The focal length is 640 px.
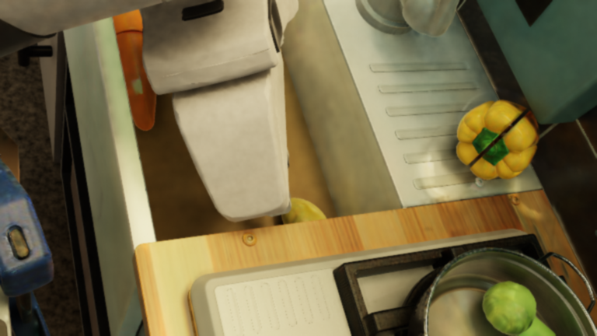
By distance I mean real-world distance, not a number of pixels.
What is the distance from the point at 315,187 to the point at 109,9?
0.848 feet

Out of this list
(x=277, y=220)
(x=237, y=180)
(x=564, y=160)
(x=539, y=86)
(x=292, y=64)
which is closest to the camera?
(x=237, y=180)

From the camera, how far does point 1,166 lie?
0.279m

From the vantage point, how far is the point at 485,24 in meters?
0.478

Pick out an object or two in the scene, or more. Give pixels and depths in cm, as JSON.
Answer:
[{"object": "green broccoli", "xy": [504, 314], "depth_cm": 31.2}, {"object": "yellow bell pepper", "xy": [504, 150], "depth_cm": 39.3}]

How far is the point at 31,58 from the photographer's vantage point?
0.981 meters

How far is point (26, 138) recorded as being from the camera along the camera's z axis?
2.996 ft

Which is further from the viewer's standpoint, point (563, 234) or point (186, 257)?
point (563, 234)

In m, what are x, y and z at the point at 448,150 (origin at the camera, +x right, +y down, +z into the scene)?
(0.100, -0.012, 0.429)

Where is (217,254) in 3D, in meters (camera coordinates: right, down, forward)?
(-0.043, 0.046, 0.338)

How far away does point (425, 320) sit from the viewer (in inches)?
11.29

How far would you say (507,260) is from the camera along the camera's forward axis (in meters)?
0.327

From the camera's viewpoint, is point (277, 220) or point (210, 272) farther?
point (277, 220)

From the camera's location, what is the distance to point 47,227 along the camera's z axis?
33.86 inches

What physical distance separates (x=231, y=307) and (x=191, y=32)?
13.5 centimetres

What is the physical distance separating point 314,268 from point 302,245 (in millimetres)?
22

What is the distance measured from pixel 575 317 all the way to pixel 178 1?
25.7cm

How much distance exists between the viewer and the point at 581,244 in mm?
415
